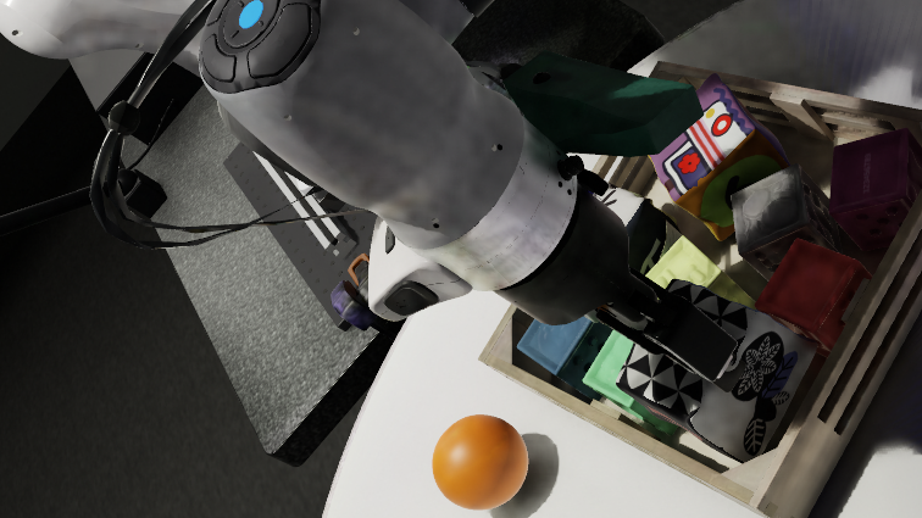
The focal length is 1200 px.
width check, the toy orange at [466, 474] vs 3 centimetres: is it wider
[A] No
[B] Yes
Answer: B
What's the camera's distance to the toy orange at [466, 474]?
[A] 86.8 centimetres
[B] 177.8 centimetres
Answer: A
